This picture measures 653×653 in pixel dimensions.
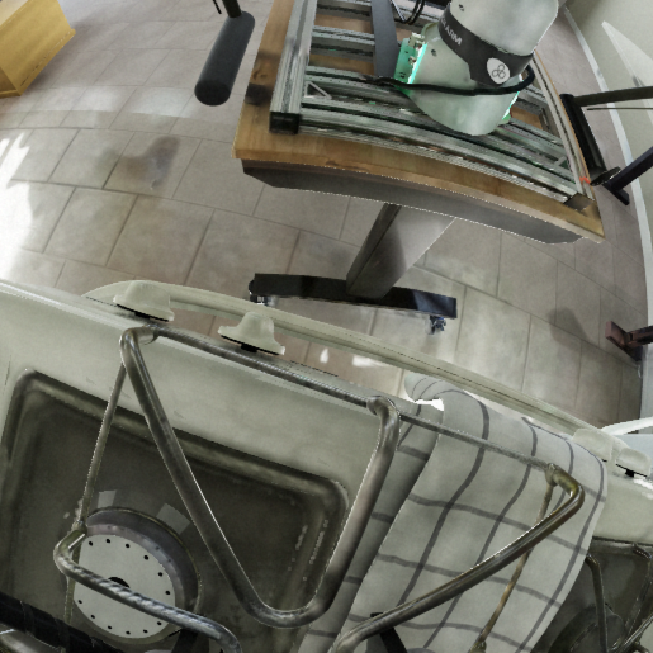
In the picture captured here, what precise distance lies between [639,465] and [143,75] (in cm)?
208.3

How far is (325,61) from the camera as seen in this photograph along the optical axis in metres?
0.507

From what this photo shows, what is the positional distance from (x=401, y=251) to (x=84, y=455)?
0.666 m

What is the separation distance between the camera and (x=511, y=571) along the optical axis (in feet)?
0.589

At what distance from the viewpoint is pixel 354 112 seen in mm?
436

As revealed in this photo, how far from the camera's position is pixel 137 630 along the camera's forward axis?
0.145 m

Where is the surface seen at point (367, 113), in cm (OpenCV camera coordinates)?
(6.1, -28.3, 43.6)

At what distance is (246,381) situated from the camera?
0.183 metres

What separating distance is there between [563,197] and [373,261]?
1.381ft

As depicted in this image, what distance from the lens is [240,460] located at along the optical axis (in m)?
0.186

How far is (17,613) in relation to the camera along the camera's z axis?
0.064 metres

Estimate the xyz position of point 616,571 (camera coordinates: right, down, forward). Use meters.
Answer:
(0.294, 0.219, 0.224)

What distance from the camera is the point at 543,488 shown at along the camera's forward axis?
0.600 feet

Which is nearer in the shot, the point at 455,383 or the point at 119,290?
the point at 119,290

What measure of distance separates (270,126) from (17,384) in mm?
419

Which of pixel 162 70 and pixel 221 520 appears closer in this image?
pixel 221 520

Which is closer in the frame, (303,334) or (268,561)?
(268,561)
